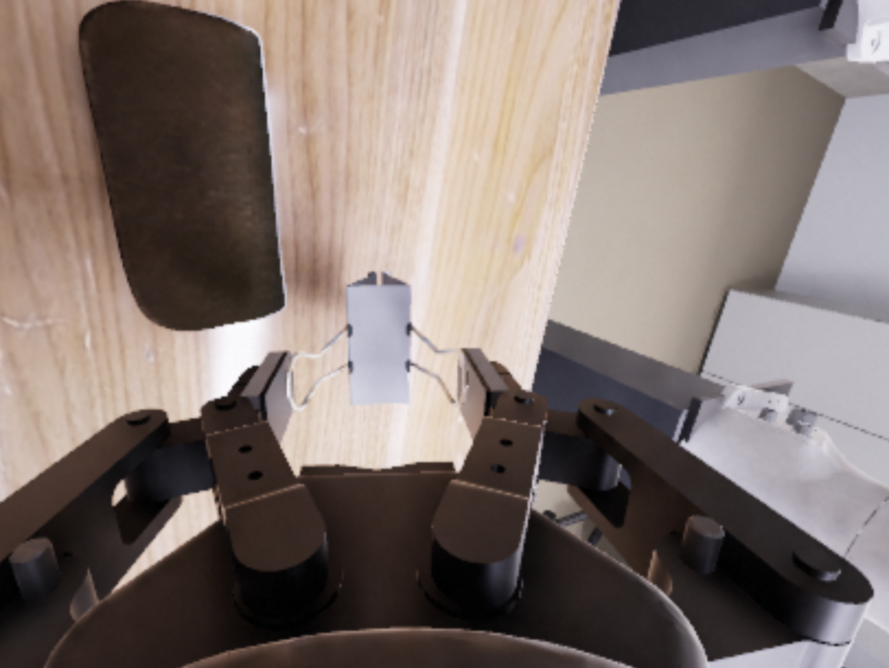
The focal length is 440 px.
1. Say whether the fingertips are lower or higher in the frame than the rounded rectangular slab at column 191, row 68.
The fingertips are lower in the frame.
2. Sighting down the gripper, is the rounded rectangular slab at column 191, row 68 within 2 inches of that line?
No.
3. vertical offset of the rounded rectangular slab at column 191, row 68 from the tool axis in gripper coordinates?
It's 4.0 inches up in the gripper's frame.
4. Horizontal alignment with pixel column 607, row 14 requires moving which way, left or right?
right
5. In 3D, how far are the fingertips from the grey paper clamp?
Something like 1.1 inches.
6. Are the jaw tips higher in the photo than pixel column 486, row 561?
Yes.
